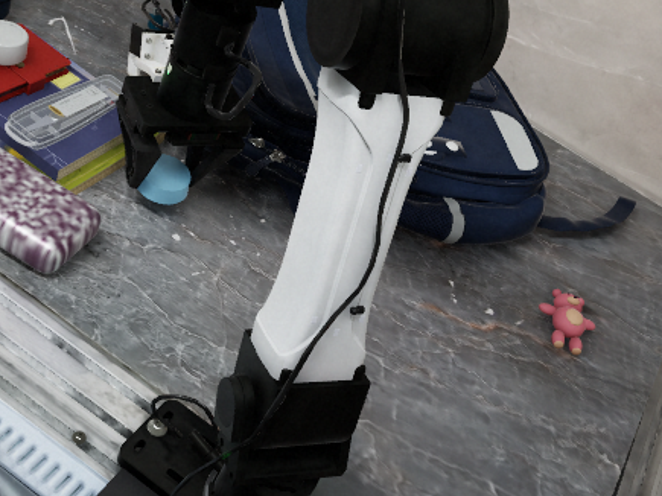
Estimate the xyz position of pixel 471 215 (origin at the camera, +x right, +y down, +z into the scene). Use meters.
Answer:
(0.146, -0.034, 1.012)

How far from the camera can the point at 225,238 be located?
90.9 cm

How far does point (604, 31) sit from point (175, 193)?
633mm

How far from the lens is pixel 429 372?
2.904 feet

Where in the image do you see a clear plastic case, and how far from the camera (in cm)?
(60, 124), 86.8 cm

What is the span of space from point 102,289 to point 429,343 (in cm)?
31.0

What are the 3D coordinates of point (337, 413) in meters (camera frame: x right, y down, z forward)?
(0.004, 0.106, 0.619)

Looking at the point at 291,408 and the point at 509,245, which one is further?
the point at 509,245

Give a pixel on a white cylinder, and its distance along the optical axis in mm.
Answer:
(2, 46), 880 mm

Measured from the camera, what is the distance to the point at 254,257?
90.5cm

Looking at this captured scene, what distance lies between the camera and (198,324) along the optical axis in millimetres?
822

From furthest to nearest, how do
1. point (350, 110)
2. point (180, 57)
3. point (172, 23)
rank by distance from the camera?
point (172, 23)
point (180, 57)
point (350, 110)

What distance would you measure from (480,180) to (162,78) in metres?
0.390

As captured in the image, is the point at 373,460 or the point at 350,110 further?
the point at 373,460

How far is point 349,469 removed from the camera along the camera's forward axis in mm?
775

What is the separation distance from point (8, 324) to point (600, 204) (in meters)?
0.746

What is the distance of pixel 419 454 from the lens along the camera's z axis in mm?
813

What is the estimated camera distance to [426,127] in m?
0.533

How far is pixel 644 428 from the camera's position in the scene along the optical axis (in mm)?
953
